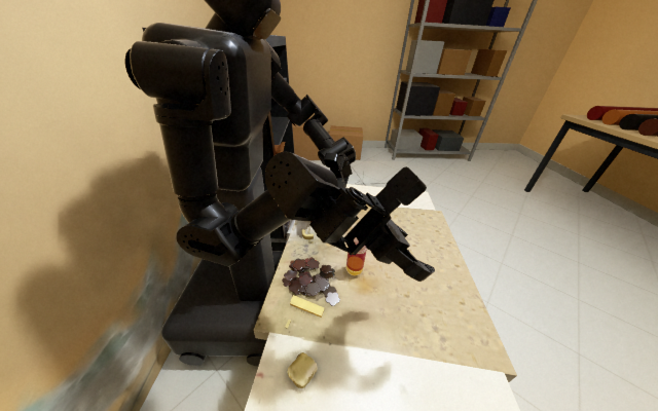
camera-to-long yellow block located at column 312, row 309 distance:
63.3 centimetres
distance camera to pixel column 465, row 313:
65.3 centimetres
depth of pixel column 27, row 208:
56.3 centimetres
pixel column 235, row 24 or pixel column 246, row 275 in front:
pixel column 235, row 24
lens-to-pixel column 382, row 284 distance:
72.2 centimetres
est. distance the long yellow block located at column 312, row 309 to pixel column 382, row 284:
23.0 centimetres
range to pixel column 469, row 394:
50.2 centimetres
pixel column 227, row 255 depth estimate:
46.0 centimetres
